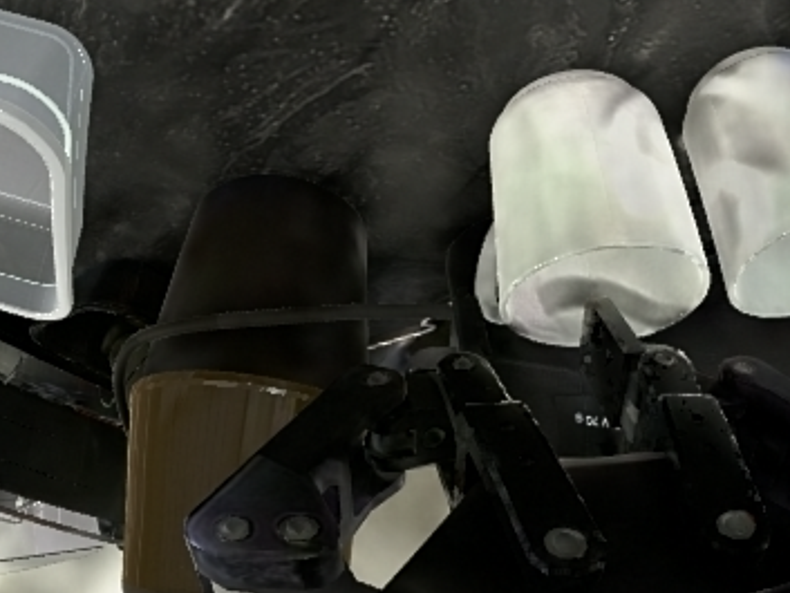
* **tool-frame up/down offset to the white mug at x=766, y=153:** Up 51 millimeters.
* **tool-frame up/down offset to the white cup at x=623, y=191:** Up 35 millimeters.
* **the white mug at x=766, y=153 left-right relation to gripper:** Right.
* **the white mug at x=766, y=153 along-axis offset from the fingertips:** 29 millimeters.
* **the white cup at x=623, y=191 L/R of the gripper:** Right.
